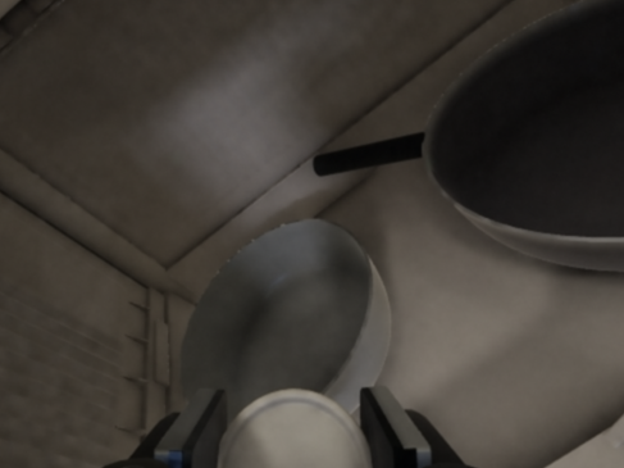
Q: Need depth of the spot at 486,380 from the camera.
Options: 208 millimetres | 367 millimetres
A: 208 millimetres
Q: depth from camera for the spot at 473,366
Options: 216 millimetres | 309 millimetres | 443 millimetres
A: 216 millimetres
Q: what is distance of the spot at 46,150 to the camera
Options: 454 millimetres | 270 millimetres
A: 270 millimetres
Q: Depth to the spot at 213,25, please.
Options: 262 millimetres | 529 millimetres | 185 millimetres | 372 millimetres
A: 262 millimetres
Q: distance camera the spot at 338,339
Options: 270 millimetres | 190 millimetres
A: 270 millimetres
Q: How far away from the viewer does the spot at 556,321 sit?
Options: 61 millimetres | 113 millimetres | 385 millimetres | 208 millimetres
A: 208 millimetres
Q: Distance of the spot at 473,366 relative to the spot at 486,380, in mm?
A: 10 millimetres
